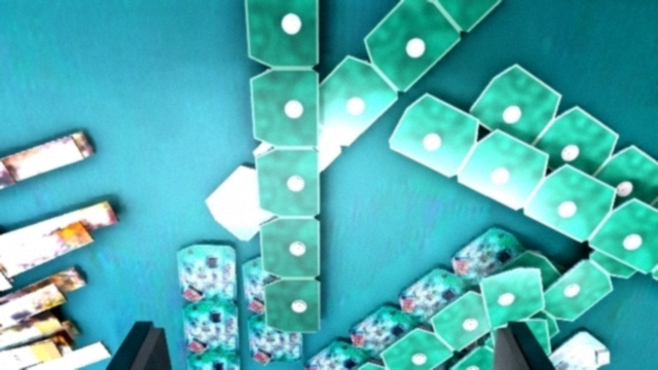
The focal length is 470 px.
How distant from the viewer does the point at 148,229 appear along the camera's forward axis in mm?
193

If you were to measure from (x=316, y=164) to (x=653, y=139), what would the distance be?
5.12 inches

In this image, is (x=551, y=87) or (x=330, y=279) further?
(x=330, y=279)

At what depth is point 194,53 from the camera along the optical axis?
0.165m

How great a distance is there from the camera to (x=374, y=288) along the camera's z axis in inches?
8.11

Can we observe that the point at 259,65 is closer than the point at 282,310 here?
Yes

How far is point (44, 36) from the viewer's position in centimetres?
16.2

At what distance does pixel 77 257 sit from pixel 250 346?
85 millimetres

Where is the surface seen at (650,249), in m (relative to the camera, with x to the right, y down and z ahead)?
(0.123, 0.025, 0.179)

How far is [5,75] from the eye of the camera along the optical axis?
0.168 metres

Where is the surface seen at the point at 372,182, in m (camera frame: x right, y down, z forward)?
(0.017, -0.001, 0.186)

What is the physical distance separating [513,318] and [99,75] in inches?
7.39

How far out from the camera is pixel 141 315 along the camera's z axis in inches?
8.31

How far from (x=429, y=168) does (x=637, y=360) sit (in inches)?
5.82

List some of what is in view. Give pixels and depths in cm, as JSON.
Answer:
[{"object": "green circuit board strip", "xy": [283, 122], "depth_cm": 16.8}]

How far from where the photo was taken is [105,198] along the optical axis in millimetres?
188

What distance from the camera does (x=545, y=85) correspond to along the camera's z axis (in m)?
0.168
